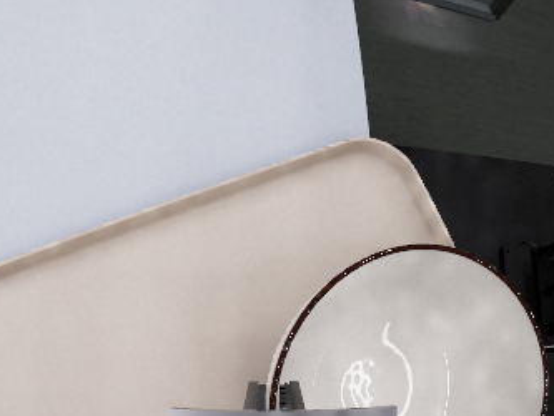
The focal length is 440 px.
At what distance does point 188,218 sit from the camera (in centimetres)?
23.7

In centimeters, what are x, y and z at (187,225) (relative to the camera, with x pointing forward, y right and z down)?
(23.6, -4.9, 1.0)

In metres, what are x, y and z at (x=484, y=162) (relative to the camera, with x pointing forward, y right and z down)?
(0.710, 0.365, -0.079)

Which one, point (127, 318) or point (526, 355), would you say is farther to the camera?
point (127, 318)

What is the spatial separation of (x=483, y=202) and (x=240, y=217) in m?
0.573

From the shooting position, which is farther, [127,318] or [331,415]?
[127,318]

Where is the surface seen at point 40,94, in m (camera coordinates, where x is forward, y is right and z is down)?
(0.248, -0.152, -0.073)

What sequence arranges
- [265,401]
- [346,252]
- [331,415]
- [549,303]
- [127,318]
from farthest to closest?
[549,303]
[346,252]
[127,318]
[265,401]
[331,415]

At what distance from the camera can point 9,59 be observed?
0.252 m

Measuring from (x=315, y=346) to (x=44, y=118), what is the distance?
0.207 metres

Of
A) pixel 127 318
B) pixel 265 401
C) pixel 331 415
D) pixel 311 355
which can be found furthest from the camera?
pixel 127 318

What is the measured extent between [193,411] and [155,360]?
0.589 feet

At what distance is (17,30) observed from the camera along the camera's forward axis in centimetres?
26.0

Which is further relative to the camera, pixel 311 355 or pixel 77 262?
pixel 77 262

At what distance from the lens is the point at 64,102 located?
0.816 feet

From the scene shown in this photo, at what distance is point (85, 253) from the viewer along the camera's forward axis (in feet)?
0.723

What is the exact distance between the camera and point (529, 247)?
65.6cm

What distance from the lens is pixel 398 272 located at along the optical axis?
18.1 centimetres

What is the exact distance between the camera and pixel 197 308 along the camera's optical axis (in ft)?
0.729

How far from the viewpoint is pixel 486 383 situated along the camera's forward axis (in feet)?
0.589

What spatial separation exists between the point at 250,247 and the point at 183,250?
0.036 meters

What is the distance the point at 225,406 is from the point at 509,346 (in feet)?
0.461

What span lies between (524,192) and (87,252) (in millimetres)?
735
